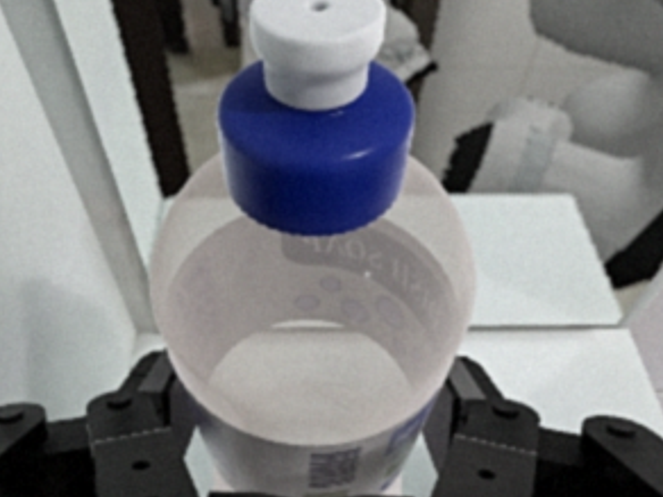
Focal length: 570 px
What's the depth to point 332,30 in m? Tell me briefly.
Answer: It's roughly 0.065 meters from the lens.
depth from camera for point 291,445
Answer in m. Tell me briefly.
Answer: 0.094 meters or so.
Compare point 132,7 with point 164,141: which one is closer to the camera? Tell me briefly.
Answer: Point 132,7 is closest.
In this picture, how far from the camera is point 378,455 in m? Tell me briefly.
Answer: It's roughly 0.105 meters from the lens.
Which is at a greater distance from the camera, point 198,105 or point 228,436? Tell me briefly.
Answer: Point 198,105 is further away.
